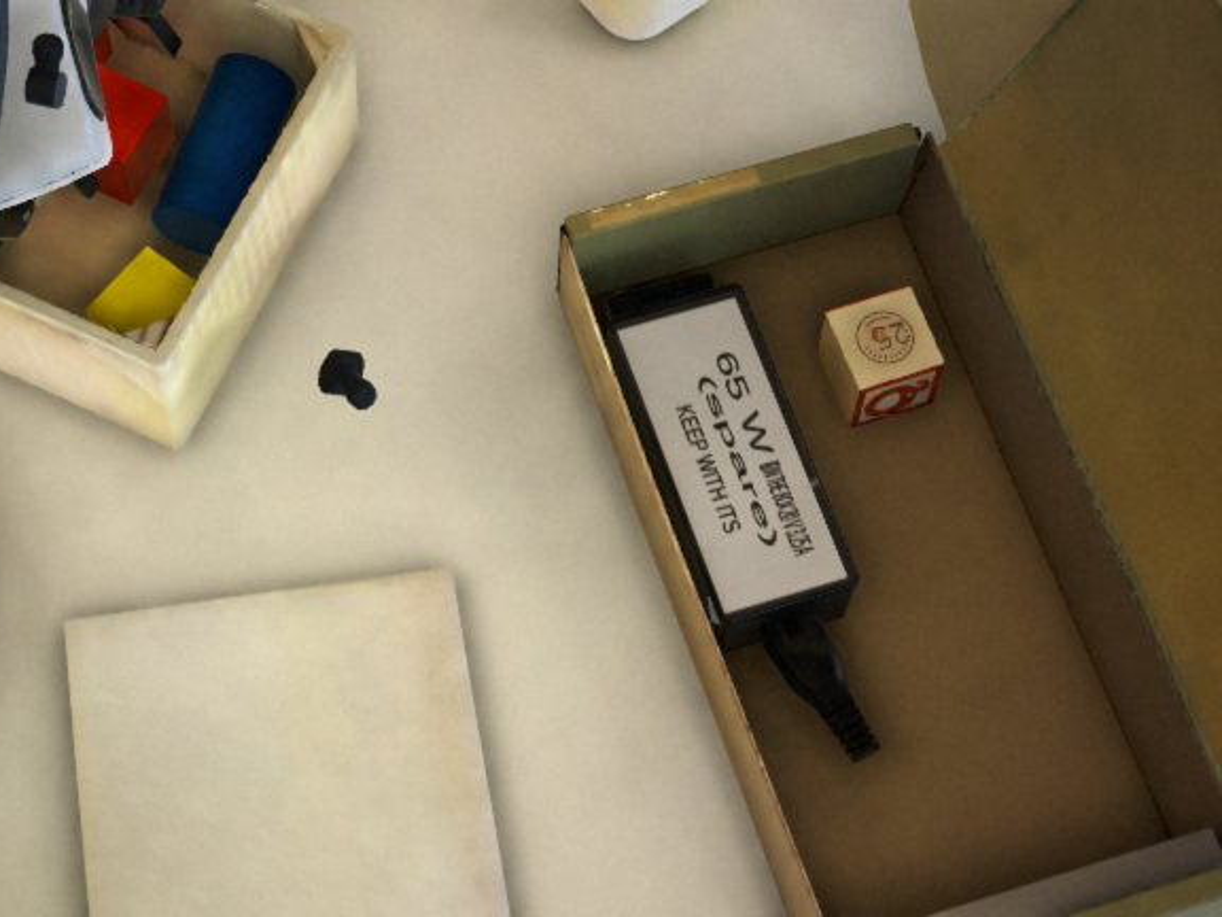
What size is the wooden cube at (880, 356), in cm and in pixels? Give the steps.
Real size ≈ 4.0 cm
Edge pixels: (861, 299), (899, 413)
Apparent size = sqrt((899 - 861)^2 + (413 - 299)^2) = 120 px
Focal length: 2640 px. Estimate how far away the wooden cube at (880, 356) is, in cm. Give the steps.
Depth = focal length * real size / apparent size = 2640 * 4.0 / 120 = 88.0 cm
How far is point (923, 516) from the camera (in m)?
0.830
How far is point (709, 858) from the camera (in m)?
0.789
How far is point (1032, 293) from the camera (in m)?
0.804
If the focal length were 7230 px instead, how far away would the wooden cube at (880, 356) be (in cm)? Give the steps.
Depth = focal length * real size / apparent size = 7230 * 4.0 / 120 = 241.0 cm
